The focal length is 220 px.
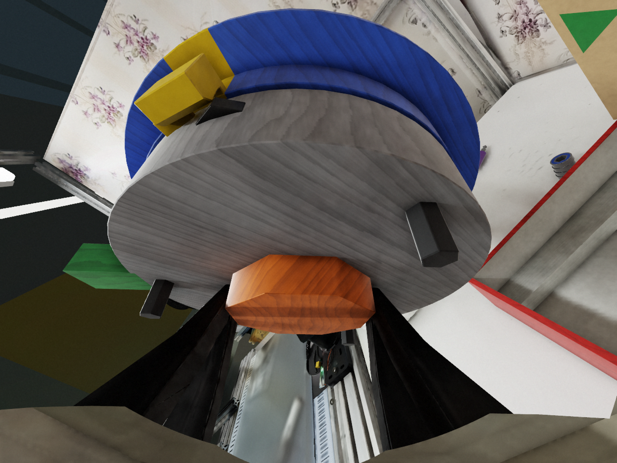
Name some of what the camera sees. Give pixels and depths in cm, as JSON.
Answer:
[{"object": "housing", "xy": [364, 176], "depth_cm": 5.2}]

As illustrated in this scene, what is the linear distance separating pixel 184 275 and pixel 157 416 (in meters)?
0.055

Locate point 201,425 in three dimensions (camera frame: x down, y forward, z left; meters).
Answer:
(0.068, 0.077, 0.038)

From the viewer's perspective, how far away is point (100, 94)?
0.628 m

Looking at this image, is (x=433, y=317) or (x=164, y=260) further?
(x=433, y=317)

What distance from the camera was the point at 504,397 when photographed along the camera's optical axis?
0.773 feet

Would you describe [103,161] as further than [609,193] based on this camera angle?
Yes

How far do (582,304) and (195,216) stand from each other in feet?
1.208

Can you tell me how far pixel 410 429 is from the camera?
7.9cm

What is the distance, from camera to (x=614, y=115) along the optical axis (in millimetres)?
245

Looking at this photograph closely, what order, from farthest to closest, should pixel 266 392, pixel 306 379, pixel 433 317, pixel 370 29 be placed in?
pixel 266 392 > pixel 306 379 > pixel 433 317 > pixel 370 29

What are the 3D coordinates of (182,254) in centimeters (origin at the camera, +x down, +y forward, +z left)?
(0.9, 8.2, 4.7)

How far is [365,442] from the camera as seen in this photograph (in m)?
0.325

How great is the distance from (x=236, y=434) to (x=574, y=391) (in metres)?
0.748

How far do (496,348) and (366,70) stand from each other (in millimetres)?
348

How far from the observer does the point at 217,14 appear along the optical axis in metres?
0.573

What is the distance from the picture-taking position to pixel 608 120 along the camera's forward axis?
0.326m

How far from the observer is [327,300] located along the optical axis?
7.7 cm
